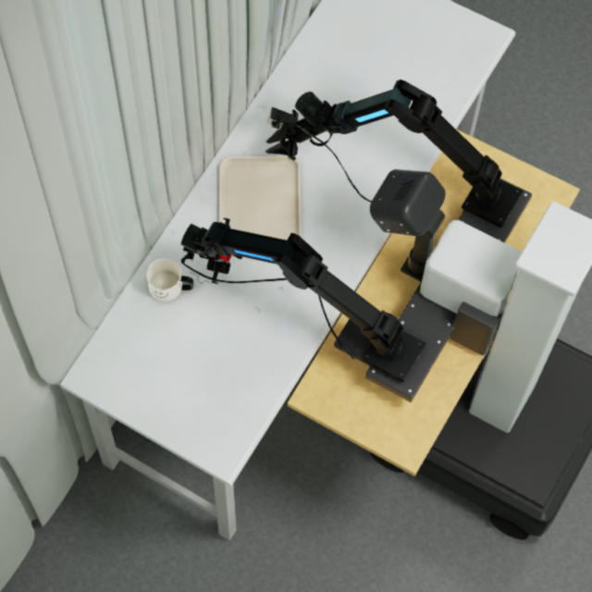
Width-wise, the cream mug at (160, 283) comes in at 0.11 m.
